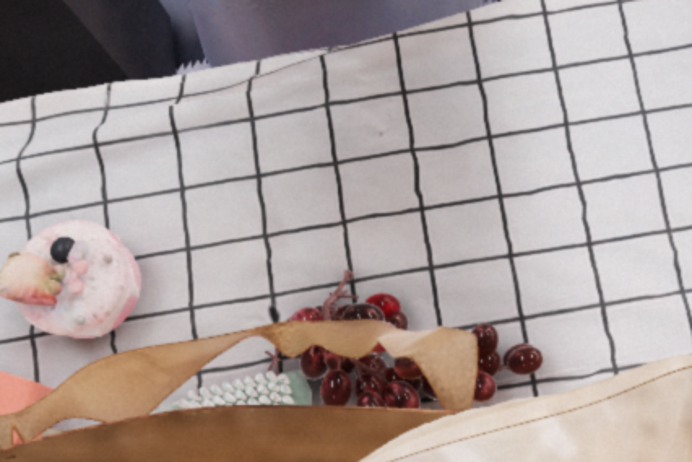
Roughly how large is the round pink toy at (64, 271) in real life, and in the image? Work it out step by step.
Real size ~ 6.9 cm
Edge pixels: (30, 239), (120, 323)
Size in pixels = sqrt((120 - 30)**2 + (323 - 239)**2) = 123 px
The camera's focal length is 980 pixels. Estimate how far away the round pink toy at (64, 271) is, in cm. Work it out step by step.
Distance = focal length * real size / size in pixels = 980 * 6.9 / 123 = 55.0 cm
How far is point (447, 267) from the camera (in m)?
0.58
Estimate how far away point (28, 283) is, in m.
0.54
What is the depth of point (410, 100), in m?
0.61
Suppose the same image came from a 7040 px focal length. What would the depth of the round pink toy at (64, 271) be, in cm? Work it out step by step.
Distance = focal length * real size / size in pixels = 7040 * 6.9 / 123 = 394.9 cm
